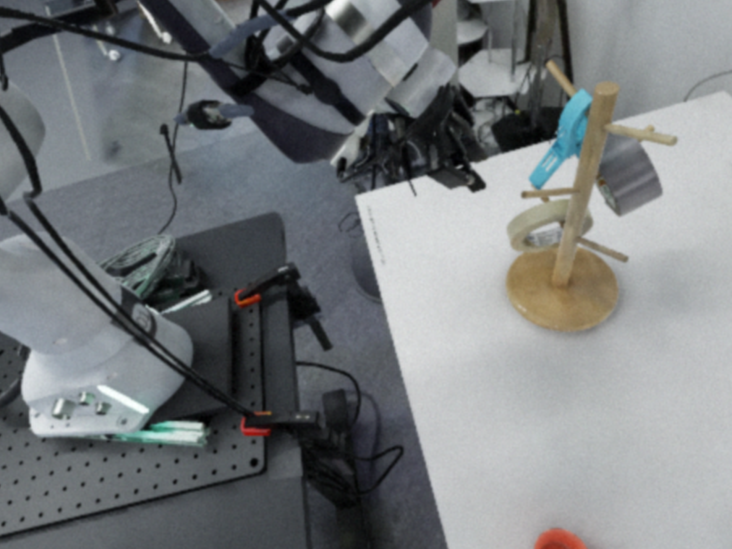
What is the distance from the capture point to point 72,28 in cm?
27.8

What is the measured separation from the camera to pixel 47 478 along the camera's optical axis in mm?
598

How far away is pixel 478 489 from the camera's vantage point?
584 millimetres

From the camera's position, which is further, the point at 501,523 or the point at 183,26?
the point at 501,523

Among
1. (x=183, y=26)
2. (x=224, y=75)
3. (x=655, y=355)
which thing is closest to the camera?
(x=183, y=26)

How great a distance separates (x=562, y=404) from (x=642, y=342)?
0.494 feet

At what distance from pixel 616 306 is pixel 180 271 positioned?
68.2 cm

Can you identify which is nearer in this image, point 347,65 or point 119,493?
point 347,65

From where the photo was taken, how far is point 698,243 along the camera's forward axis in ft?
2.412

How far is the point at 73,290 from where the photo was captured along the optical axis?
468 mm

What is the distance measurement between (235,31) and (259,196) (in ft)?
6.430

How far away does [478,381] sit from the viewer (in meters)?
0.669

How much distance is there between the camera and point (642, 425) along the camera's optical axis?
0.593m

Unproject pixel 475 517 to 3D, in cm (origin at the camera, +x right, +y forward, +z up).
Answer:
(13.5, 56.6, -30.0)

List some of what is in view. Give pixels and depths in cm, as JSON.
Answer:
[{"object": "wooden mug stand", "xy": [559, 305], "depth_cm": 70.1}, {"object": "blue clamp", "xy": [572, 117], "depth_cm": 50.3}, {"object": "beige tape roll", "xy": [549, 242], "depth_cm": 70.9}]

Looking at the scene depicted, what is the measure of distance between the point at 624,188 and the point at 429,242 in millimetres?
353

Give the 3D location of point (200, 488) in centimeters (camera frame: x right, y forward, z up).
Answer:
(-20.2, 55.6, -26.0)

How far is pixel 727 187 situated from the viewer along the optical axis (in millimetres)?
789
